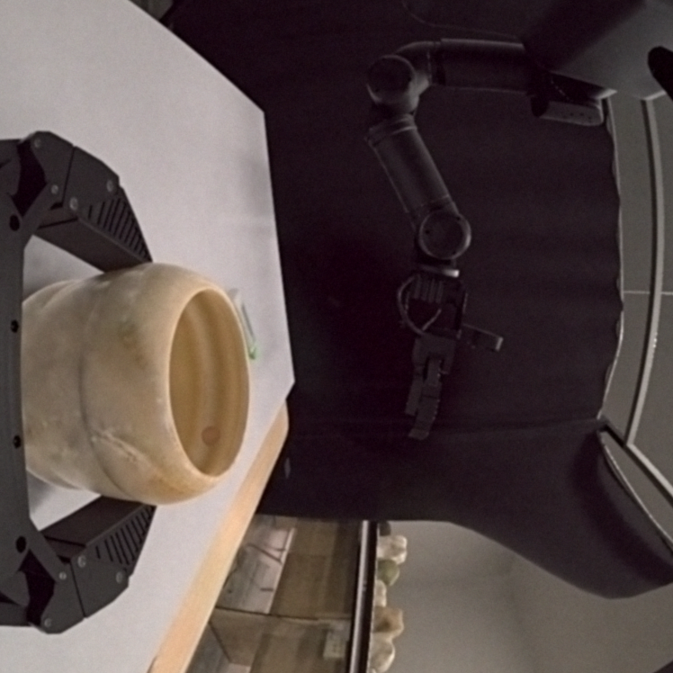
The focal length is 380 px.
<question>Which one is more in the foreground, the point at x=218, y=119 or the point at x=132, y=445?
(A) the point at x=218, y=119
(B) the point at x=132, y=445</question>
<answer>(B) the point at x=132, y=445</answer>
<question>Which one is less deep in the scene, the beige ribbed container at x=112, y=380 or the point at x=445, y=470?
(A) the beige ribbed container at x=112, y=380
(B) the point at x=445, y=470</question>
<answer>(A) the beige ribbed container at x=112, y=380</answer>
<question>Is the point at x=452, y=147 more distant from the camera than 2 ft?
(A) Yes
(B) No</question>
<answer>(A) Yes</answer>
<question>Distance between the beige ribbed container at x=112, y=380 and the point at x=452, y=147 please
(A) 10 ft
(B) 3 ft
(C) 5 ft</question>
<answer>(C) 5 ft</answer>
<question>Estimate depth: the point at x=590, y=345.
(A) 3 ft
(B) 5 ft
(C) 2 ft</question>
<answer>(B) 5 ft</answer>
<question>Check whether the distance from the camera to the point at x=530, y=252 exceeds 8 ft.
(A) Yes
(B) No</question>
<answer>(B) No</answer>
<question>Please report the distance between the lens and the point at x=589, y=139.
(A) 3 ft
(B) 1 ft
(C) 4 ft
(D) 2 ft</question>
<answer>(C) 4 ft</answer>
